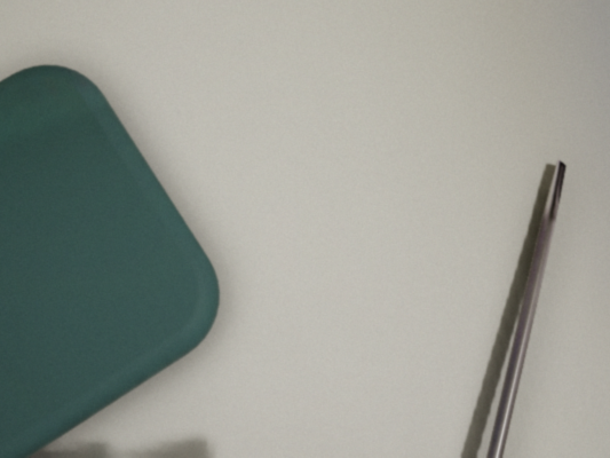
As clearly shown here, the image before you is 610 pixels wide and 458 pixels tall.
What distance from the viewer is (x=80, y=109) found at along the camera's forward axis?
0.161m

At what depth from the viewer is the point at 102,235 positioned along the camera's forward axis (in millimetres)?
155

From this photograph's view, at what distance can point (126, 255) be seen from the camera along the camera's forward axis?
154mm

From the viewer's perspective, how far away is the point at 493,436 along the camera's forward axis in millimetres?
152

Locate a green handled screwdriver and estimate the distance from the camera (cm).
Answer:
(548,231), 16.5 cm

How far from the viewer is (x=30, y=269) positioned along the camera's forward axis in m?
0.153

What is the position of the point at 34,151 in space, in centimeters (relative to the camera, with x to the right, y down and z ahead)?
(-6.0, -1.7, 15.9)

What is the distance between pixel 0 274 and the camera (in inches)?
6.00

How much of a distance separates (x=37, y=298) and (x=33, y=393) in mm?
20

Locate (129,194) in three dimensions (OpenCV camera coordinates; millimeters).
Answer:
(-39, -8, 157)

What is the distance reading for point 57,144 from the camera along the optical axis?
159 mm

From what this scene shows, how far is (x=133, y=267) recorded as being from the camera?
0.154m

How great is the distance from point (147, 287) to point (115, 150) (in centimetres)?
3.2
